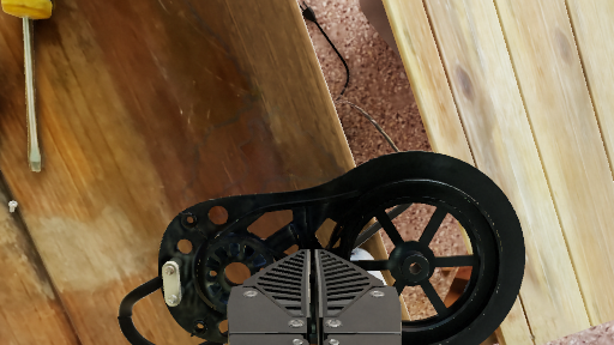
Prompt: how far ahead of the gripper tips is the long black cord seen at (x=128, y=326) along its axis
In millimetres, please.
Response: 12 millimetres.

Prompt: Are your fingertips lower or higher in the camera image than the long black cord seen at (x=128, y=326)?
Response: Higher.

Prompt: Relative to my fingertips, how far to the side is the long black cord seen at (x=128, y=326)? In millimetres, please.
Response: 94 millimetres to the left.

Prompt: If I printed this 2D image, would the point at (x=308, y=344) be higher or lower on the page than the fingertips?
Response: Lower.

